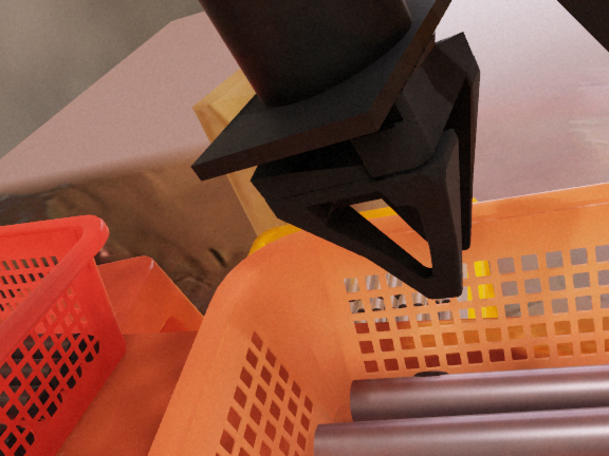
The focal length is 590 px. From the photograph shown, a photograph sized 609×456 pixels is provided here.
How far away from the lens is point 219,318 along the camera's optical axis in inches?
10.08

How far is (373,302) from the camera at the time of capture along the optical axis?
1041 millimetres

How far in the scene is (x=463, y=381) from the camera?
0.276 meters

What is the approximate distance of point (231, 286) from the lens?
0.272 m

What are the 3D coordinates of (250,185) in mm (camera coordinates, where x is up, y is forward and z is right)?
(97, 1351, -123)

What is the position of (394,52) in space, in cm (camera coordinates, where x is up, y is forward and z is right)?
(5.1, 17.0, 2.6)

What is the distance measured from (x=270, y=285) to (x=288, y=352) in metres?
0.035

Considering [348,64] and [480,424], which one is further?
[480,424]

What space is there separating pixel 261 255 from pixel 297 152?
0.127 m

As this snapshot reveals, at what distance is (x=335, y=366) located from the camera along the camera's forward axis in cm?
30.9

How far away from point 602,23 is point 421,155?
2.20 inches

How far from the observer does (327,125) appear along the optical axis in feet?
0.501

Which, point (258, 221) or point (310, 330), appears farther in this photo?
point (258, 221)

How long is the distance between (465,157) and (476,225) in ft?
0.161

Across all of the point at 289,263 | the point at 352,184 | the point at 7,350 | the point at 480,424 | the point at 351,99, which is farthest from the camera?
the point at 7,350

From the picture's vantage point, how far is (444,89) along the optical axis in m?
0.189

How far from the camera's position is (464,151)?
21.9cm

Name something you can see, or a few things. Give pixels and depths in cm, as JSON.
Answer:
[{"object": "red basket", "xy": [0, 246], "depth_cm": 44.2}]
